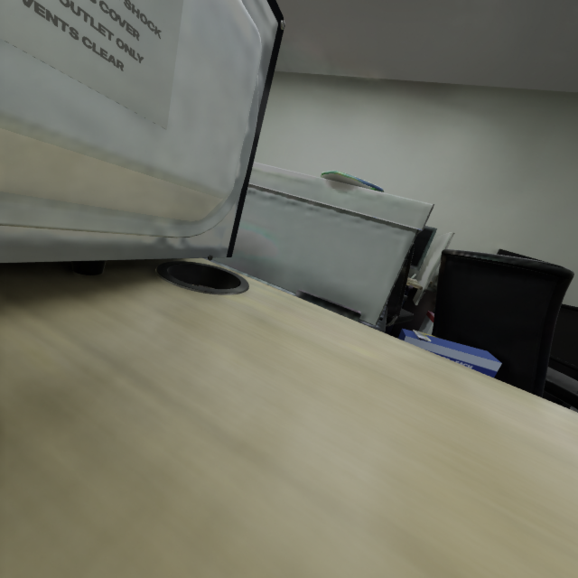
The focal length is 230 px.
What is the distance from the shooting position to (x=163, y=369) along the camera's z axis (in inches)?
4.33

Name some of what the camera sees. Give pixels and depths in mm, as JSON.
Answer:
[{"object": "black round fixture", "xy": [224, 284], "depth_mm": 290}]

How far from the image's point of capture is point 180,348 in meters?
0.128

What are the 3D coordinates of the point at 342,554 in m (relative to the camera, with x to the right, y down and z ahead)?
(0.015, 0.075, 0.065)

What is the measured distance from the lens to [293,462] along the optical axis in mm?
86

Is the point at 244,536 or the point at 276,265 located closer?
the point at 244,536

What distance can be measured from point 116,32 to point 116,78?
1.6cm

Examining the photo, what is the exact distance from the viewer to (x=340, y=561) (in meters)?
0.064

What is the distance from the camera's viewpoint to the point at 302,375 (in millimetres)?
138

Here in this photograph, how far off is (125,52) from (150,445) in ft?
0.532

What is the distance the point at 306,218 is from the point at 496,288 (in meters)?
0.757

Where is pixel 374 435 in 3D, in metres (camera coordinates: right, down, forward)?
(0.041, 0.070, 0.110)

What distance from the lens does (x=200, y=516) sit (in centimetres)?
6.4

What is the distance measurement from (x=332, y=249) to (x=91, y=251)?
37.5cm

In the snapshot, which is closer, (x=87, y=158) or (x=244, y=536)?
(x=244, y=536)

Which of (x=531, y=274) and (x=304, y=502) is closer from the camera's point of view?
(x=304, y=502)

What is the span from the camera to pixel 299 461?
8.7 centimetres

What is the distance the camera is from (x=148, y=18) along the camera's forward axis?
105 mm
